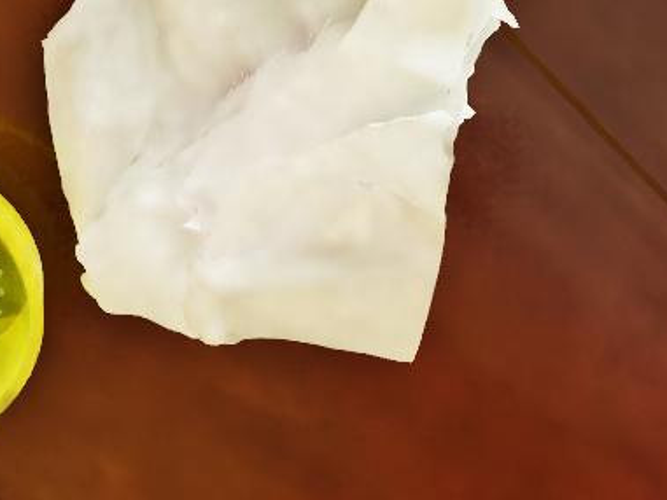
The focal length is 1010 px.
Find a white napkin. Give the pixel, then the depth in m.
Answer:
[307,145], 0.181 m

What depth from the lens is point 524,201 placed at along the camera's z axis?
23.4 centimetres

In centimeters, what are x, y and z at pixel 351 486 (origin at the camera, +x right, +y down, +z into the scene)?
(0.4, 6.0, 25.2)

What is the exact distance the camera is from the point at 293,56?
19.5cm

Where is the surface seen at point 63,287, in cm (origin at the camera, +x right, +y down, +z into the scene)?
(-6.1, 0.9, 23.6)

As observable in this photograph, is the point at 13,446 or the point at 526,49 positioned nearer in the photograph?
the point at 526,49

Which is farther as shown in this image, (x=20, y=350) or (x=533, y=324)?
(x=533, y=324)

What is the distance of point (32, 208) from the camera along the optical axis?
231 millimetres

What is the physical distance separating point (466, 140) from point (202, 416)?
0.091m

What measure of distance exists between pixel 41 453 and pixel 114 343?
0.110ft

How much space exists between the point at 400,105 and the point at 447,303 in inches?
3.07

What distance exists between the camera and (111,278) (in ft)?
0.668

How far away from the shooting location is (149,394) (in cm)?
24.3

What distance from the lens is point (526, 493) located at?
0.833 ft

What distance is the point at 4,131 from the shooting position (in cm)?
22.7

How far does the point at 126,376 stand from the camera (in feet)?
0.794

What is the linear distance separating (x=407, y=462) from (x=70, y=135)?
0.366 ft

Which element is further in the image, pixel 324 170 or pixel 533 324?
pixel 533 324
